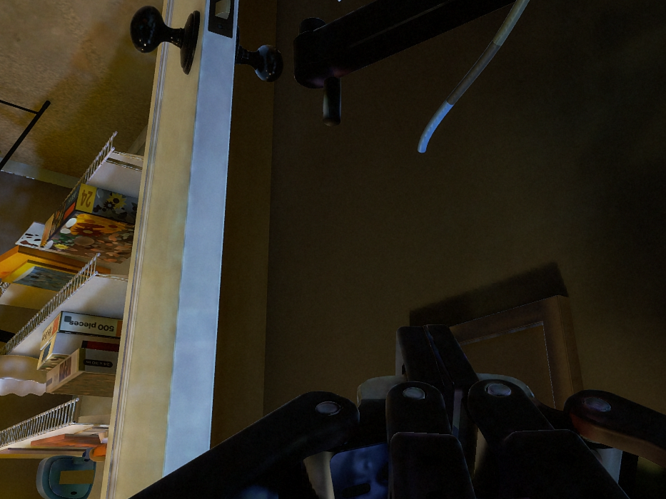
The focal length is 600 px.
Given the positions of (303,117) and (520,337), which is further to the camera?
(303,117)

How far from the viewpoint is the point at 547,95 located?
0.748 m

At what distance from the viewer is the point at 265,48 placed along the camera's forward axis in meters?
0.683

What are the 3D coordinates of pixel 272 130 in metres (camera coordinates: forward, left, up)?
(1.404, 0.143, 0.279)

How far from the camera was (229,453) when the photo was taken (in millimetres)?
101

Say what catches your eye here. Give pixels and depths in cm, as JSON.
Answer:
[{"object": "puzzle box", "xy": [76, 378], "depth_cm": 142.4}, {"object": "white door", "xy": [159, 296], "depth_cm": 70.2}, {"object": "flat orange box", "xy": [12, 259], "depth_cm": 185.1}, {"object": "flat yellow-edged box", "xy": [53, 272], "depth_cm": 193.1}, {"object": "blue toy", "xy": [61, 479], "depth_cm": 155.2}]

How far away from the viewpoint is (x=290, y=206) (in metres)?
1.252

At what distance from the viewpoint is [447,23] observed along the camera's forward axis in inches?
12.42

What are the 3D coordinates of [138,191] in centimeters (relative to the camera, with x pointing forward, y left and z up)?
(148.1, 48.2, 14.4)

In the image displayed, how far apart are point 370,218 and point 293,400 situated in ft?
2.936

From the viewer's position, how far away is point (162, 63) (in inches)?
44.97

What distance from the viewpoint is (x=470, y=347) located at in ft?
2.467

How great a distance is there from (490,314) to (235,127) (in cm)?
80.7

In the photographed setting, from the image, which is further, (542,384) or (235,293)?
(235,293)

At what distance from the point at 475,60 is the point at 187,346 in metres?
0.620

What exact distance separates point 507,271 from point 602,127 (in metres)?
0.199

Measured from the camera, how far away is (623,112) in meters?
0.656
